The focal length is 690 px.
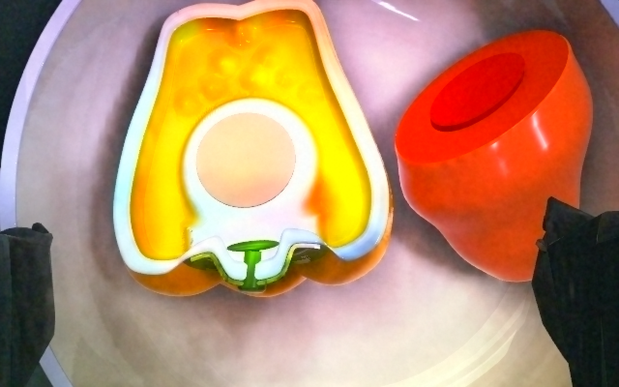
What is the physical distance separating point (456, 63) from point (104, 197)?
0.253 feet

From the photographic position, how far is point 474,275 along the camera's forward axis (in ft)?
0.473

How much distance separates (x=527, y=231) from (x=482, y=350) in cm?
3.3

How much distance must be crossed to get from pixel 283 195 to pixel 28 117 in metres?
0.047

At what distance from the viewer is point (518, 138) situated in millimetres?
112

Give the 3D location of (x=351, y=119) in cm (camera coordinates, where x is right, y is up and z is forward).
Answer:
(0.8, 1.3, 12.4)

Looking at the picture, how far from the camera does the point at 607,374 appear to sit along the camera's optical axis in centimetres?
6.6

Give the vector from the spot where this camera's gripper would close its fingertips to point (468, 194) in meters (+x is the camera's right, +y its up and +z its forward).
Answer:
(0.028, 0.006, 0.031)

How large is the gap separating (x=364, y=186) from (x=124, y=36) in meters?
0.056

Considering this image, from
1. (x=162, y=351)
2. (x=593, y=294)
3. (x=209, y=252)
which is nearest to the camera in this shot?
(x=593, y=294)

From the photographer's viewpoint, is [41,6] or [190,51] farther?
[41,6]

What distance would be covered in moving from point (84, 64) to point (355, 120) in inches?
2.07

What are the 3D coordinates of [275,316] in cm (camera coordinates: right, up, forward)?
(-0.7, -2.6, 14.4)

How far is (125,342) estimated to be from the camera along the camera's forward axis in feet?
0.448

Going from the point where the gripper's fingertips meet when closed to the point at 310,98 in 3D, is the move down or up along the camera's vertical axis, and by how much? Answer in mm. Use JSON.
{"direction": "up", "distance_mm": 24}

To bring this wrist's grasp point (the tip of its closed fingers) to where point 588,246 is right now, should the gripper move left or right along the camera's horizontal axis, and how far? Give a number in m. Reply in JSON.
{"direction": "right", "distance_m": 0.030}

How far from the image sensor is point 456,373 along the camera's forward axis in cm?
14.0

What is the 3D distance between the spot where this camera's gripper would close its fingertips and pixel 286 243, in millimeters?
34

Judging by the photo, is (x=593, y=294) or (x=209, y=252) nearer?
(x=593, y=294)

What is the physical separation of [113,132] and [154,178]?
0.022 meters

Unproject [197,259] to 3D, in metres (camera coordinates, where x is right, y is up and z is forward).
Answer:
(-0.019, -0.011, 0.119)

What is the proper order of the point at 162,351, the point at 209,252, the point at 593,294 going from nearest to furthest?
the point at 593,294
the point at 209,252
the point at 162,351

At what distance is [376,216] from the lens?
11.9 centimetres

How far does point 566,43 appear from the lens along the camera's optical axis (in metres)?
0.120

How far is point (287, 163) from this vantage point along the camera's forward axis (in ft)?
0.403

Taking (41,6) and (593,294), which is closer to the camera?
(593,294)

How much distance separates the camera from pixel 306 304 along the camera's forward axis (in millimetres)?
144
